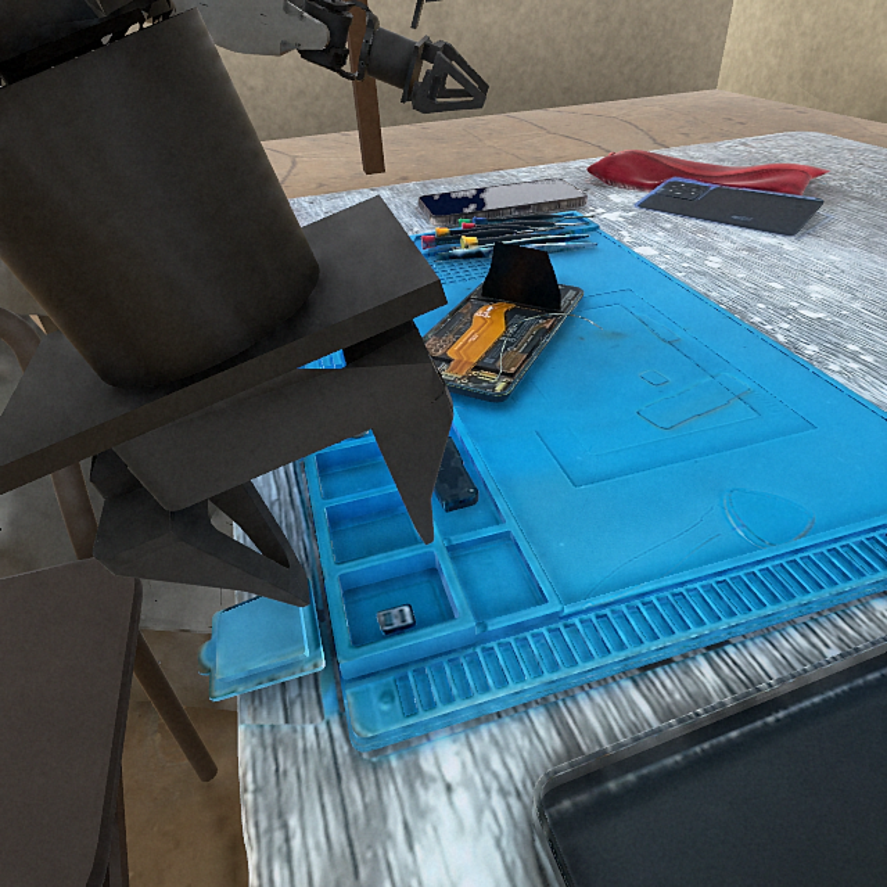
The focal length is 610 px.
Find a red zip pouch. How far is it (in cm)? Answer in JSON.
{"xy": [650, 167], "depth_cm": 70.2}
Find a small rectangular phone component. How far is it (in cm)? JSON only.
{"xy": [402, 614], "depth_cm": 23.8}
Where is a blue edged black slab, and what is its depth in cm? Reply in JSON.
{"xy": [739, 212], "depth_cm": 58.9}
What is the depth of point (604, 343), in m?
0.40
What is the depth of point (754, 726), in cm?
20.1
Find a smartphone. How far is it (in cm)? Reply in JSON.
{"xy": [523, 193], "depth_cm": 65.9}
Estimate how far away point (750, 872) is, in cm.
16.9
